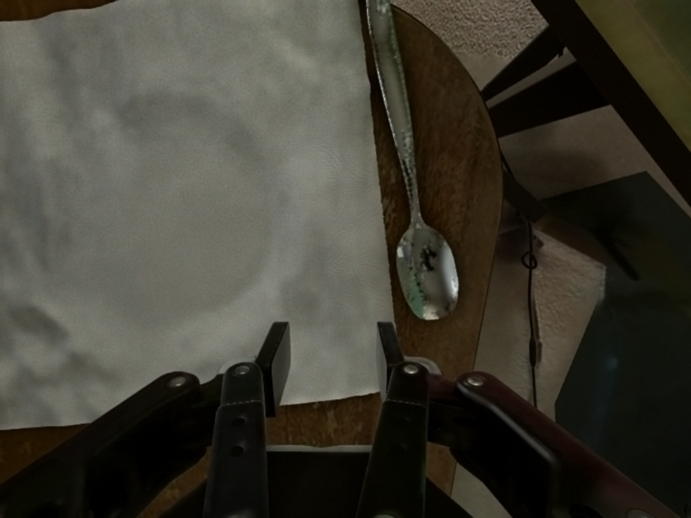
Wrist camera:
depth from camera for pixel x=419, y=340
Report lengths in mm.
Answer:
Looks like 271 mm.
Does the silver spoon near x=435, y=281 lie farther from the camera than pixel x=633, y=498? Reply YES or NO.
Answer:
YES
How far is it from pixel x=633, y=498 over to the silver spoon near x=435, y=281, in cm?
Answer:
Straight line: 18.4 cm.
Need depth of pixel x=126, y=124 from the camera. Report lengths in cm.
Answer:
Estimated at 24.2 cm.
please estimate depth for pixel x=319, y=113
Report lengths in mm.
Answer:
About 236 mm from the camera.
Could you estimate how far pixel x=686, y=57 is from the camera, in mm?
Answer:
Maybe 196 mm.
